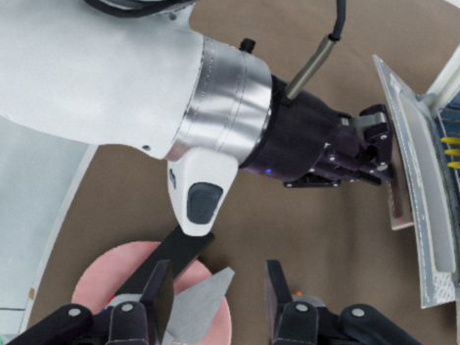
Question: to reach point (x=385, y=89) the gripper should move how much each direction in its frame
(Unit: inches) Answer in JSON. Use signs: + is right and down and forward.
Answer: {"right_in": 7.0, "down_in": -4.7, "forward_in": 7.0}

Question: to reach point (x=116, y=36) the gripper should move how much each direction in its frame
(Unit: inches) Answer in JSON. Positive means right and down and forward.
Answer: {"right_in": -2.0, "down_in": -4.7, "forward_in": 0.6}

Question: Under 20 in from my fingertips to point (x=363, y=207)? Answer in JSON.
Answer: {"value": true}

